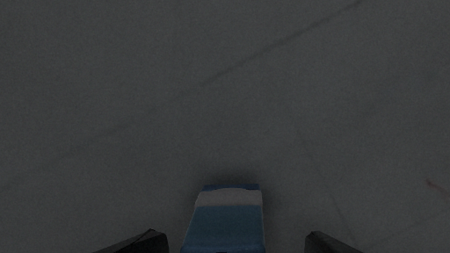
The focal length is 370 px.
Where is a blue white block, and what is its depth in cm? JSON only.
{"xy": [248, 185], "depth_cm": 14.4}
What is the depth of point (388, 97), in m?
0.145
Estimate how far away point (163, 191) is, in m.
0.149
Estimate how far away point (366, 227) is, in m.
0.153
